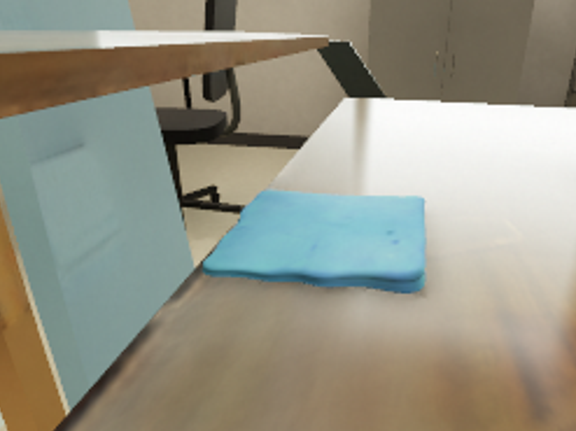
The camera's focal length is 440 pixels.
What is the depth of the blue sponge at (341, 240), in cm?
23.2
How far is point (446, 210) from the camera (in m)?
0.297
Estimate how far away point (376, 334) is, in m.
0.173
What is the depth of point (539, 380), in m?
0.153
